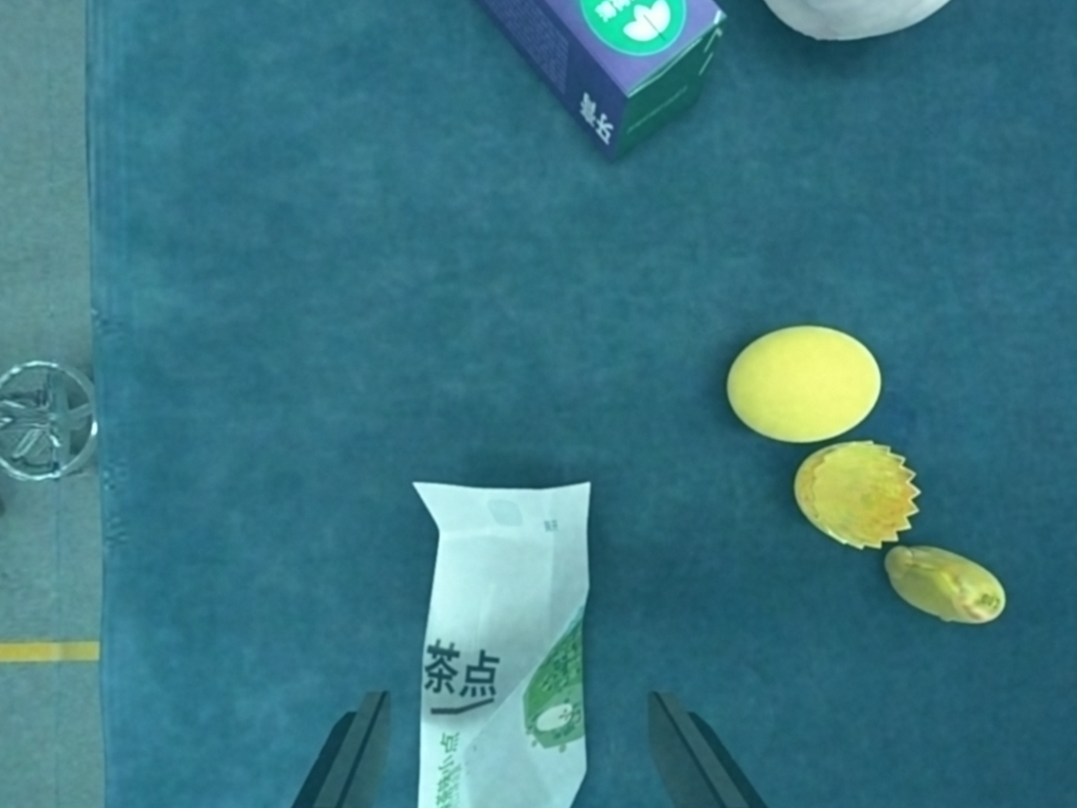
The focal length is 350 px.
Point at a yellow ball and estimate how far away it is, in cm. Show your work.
Pixel: (813, 396)
Endpoints: (803, 326), (803, 441)
Size in pixels = 441 - 326 = 115 px
Real size ≈ 4.8 cm
Depth = focal length · real size / size in pixels = 350 · 4.8 / 115 = 14.6 cm
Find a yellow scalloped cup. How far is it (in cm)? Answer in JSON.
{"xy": [857, 485], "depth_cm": 17.5}
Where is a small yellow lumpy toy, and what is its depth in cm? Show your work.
Pixel: (951, 574)
Endpoints: (929, 612), (957, 555)
Size in pixels = √((957 - 929)² + (612 - 555)²) = 64 px
Real size ≈ 2.9 cm
Depth = focal length · real size / size in pixels = 350 · 2.9 / 64 = 15.9 cm
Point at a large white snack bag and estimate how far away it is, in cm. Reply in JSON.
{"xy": [518, 697], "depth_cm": 14.5}
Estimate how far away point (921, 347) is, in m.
0.184
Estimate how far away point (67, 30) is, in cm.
97.0
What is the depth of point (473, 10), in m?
0.188
